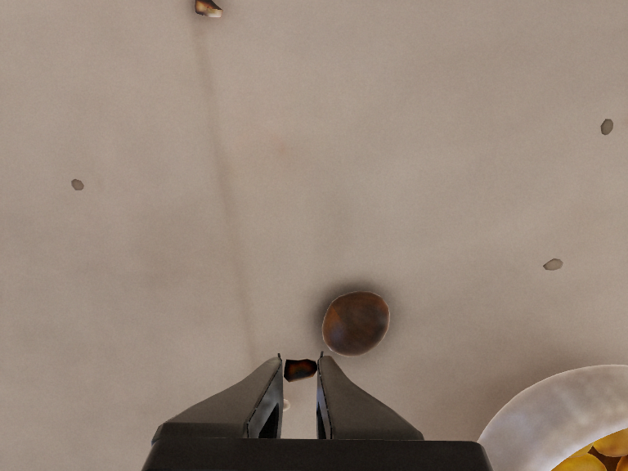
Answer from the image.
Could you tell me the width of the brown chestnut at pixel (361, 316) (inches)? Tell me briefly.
Measured across, the brown chestnut at pixel (361, 316) comes to 1.0 in.
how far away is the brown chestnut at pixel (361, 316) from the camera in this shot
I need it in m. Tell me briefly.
In camera coordinates, the brown chestnut at pixel (361, 316) has a depth of 0.207 m.
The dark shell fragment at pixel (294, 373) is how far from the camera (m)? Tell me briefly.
The dark shell fragment at pixel (294, 373) sits 0.184 m from the camera.
